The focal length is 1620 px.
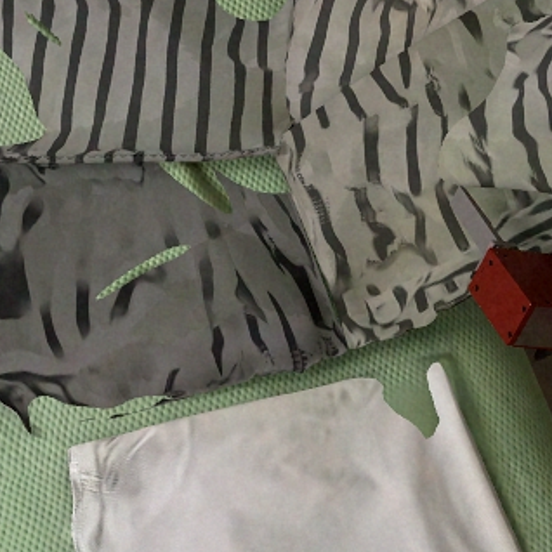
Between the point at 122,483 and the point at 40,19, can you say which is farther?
the point at 40,19

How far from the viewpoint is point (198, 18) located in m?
1.553

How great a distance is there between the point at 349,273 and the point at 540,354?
16.88 inches

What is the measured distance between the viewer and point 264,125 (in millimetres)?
1501

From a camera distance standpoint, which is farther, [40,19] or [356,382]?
[40,19]

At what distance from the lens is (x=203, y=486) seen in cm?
137.5

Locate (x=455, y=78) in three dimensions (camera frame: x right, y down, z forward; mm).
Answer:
(161, -176, 1449)

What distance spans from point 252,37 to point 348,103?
13.1 centimetres

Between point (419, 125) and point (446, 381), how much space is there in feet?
0.753

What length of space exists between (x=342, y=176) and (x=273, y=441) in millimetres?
251

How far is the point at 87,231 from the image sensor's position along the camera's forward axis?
146.4 cm

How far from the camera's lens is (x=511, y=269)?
1268 mm

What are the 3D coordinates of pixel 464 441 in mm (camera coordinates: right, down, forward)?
(165, 145, 1410)

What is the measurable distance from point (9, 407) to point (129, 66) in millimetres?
346

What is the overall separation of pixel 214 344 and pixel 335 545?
20.4 cm

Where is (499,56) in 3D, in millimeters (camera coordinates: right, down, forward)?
(199, -196, 1445)

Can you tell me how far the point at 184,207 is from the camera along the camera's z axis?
148.3cm

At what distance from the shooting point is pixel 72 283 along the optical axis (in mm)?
1442

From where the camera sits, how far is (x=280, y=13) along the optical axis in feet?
5.127

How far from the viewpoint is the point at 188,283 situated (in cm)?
144.5

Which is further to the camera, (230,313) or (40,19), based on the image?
(40,19)
